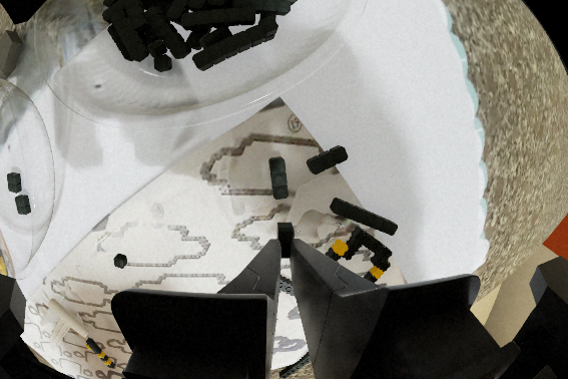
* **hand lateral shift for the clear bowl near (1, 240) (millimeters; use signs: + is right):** -255
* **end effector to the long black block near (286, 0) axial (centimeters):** 2.8
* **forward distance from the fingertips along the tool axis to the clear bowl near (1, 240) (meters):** 0.013
